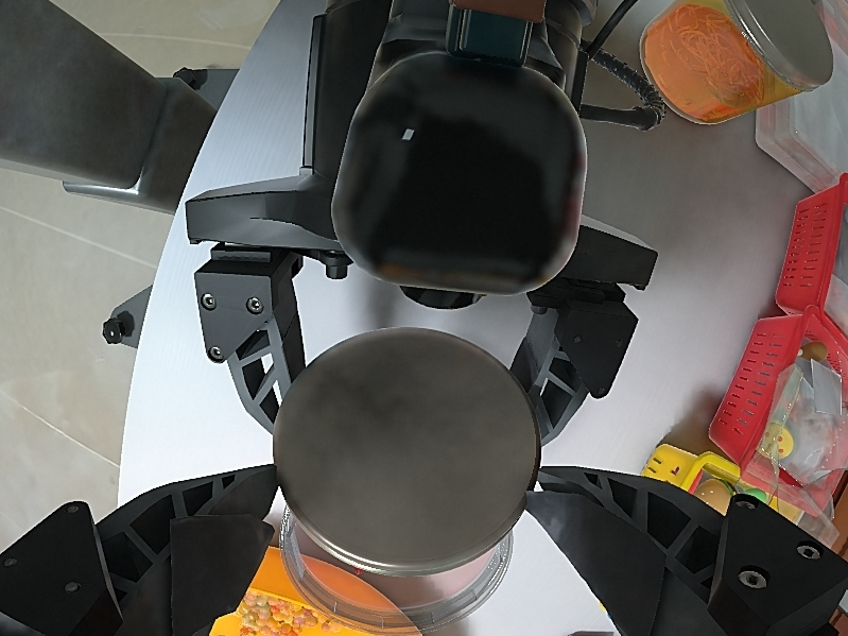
Checking alignment with the red basket at (790,296): does the arm go left or right? right
Along the gripper's forward direction, how far do the fingertips have left to the red basket at (790,296)? Give it in centimeters. 9.0 cm
Measured only along the gripper's pointing direction, how far away from the fingertips is the container at (820,440)? Give it in centimeters. 4.3 cm
Should the end effector go left or right so it's aligned with the container at (820,440)? right
Find the gripper-frame vertical offset from the pointing axis to the red basket at (790,296). Give it in centimeters. up 6.1 cm
